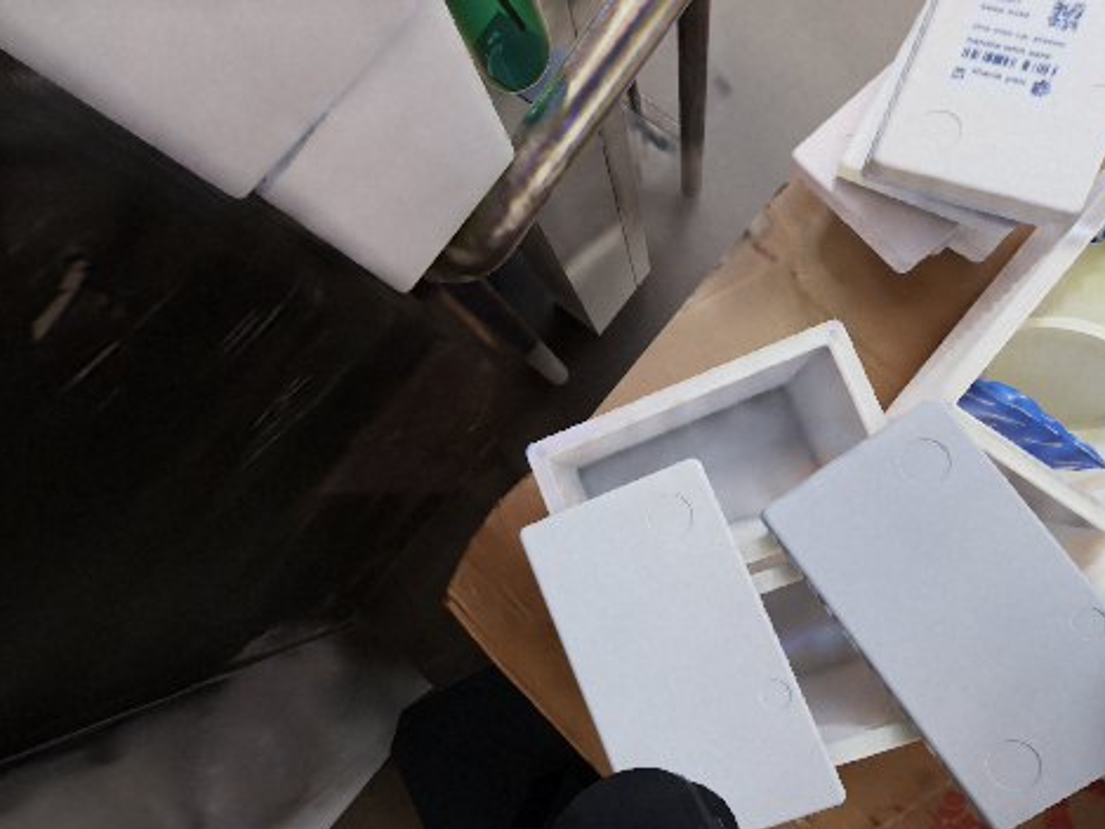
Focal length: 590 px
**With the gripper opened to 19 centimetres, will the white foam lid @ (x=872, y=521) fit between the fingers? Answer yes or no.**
yes

